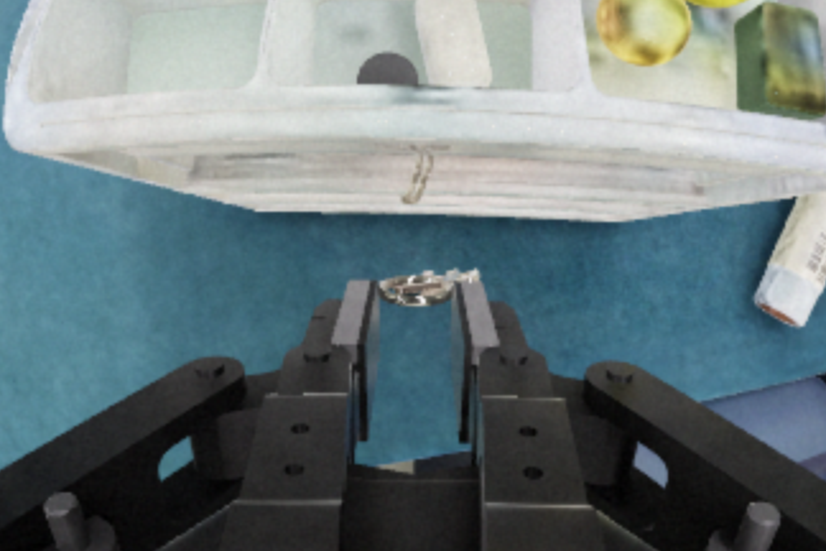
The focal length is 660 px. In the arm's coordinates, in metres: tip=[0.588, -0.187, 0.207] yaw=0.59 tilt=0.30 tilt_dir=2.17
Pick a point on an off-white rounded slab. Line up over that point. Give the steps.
Off-white rounded slab: at (437, 24)
Where the gripper would land: (415, 275)
Error right in the image ≈ 0.004 m
Error up in the image ≈ 0.077 m
Image right, in the arm's axes = (cos(yaw), sin(yaw)) = (cos(0.59), sin(0.59)) = (0.831, 0.556)
Image up, in the arm's axes = (-sin(yaw), cos(yaw)) = (-0.556, 0.831)
Move = error right × image right + error up × image up = 0.004 × (0.831, 0.556) + 0.077 × (-0.556, 0.831) = (-0.039, 0.066) m
Target = tip + move = (0.588, -0.187) + (-0.039, 0.066) = (0.549, -0.121) m
Length of the move = √((-0.039)² + 0.066²) = 0.077 m
Lined up already (within 0.02 m)? 0.077 ≥ 0.02, so no
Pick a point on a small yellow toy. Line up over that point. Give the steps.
Small yellow toy: at (653, 16)
Where the gripper would land: (415, 275)
Error right in the image ≈ 0.055 m
Error up in the image ≈ 0.076 m
Image right, in the arm's axes = (cos(yaw), sin(yaw)) = (cos(0.59), sin(0.59)) = (0.831, 0.556)
Image up, in the arm's axes = (-sin(yaw), cos(yaw)) = (-0.556, 0.831)
Move = error right × image right + error up × image up = 0.055 × (0.831, 0.556) + 0.076 × (-0.556, 0.831) = (0.003, 0.094) m
Target = tip + move = (0.588, -0.187) + (0.003, 0.094) = (0.591, -0.093) m
Length of the move = √(0.003² + 0.094²) = 0.094 m
Lined up already (within 0.02 m)? 0.094 ≥ 0.02, so no
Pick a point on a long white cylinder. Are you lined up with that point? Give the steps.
Long white cylinder: at (791, 292)
Where the gripper would land: (415, 275)
Error right in the image ≈ 0.216 m
Error up in the image ≈ 0.000 m
Image right, in the arm's axes = (cos(yaw), sin(yaw)) = (cos(0.59), sin(0.59)) = (0.831, 0.556)
Image up, in the arm's axes = (-sin(yaw), cos(yaw)) = (-0.556, 0.831)
Move = error right × image right + error up × image up = 0.216 × (0.831, 0.556) + 0.000 × (-0.556, 0.831) = (0.179, 0.120) m
Target = tip + move = (0.588, -0.187) + (0.179, 0.120) = (0.767, -0.067) m
Length of the move = √(0.179² + 0.120²) = 0.216 m
Lined up (within 0.02 m)? 0.216 ≥ 0.02, so no
